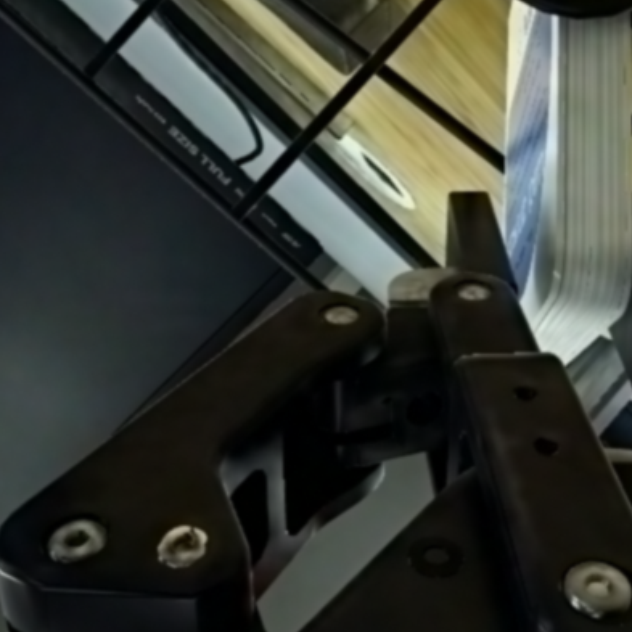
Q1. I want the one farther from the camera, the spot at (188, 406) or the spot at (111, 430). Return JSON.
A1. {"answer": "spot at (111, 430)"}

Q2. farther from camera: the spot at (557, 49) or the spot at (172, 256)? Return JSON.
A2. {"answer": "spot at (172, 256)"}

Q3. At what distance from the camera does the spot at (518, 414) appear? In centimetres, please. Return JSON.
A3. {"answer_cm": 9}

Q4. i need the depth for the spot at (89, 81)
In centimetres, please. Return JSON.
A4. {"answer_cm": 28}

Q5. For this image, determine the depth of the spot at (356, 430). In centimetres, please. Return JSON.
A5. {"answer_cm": 13}

